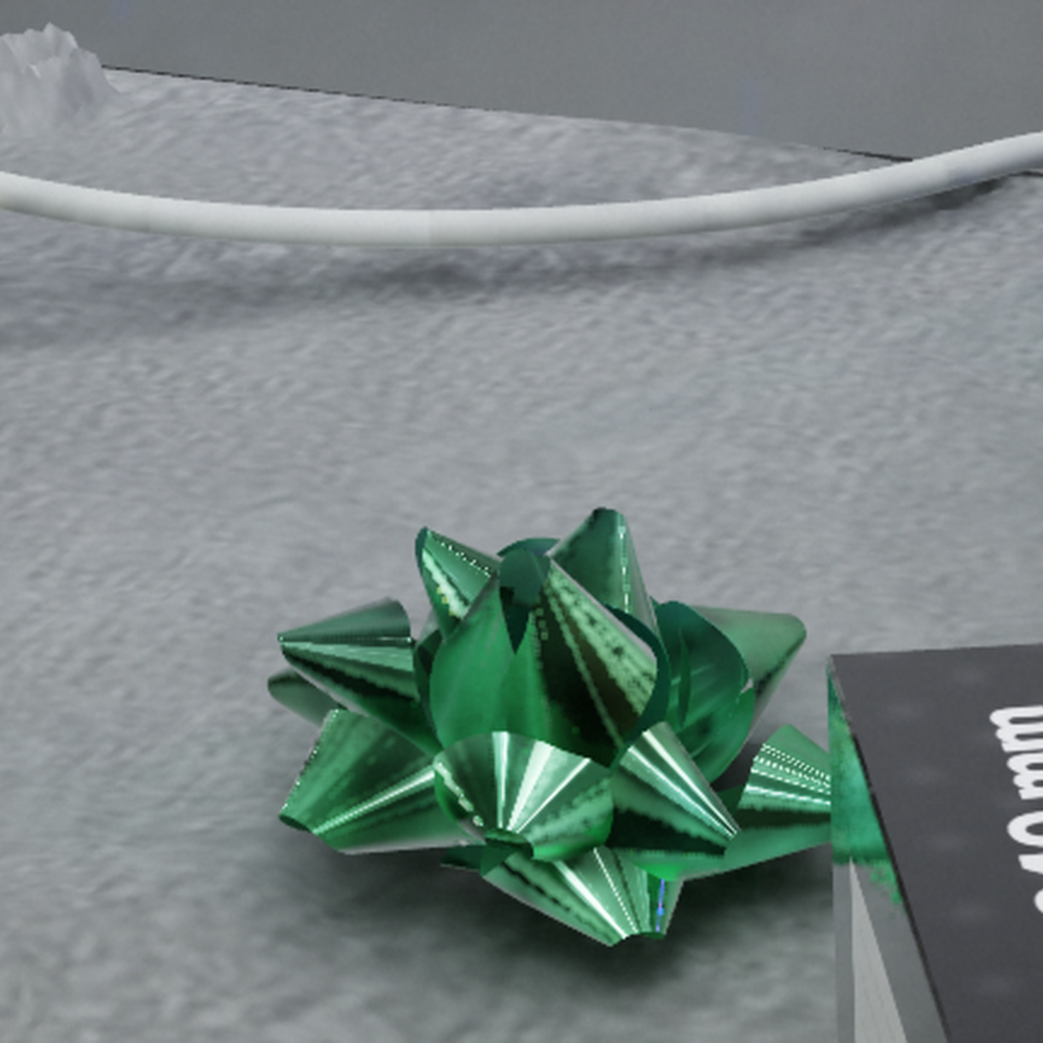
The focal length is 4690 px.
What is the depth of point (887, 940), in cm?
40.6
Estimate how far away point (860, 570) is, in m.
0.578
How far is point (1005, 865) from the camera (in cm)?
39.6
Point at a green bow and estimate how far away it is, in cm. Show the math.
Position in the image: (636, 718)
Edges: (307, 759), (767, 708)
Apparent size = sqrt((767 - 307)^2 + (759 - 708)^2) = 463 px
True size: about 5.2 cm
Distance from the camera = focal length * true size / apparent size = 4690 * 5.2 / 463 = 52.7 cm
